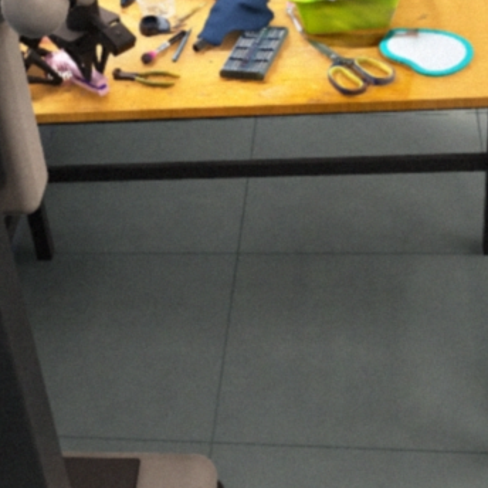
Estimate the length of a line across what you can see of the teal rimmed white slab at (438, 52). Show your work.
True size ≈ 14.1 cm
Edge pixels: (381, 52), (473, 52)
Size in the image = 473 - 381 = 92 px
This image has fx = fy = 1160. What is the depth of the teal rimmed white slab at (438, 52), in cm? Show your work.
Distance from the camera = focal length · true size / size in the image = 1160 · 14.1 / 92 = 177.8 cm
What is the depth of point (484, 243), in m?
2.726
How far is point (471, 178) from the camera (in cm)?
299.6
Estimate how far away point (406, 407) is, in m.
2.404
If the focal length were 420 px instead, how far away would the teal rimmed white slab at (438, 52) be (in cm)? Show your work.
Distance from the camera = focal length · true size / size in the image = 420 · 14.1 / 92 = 64.4 cm
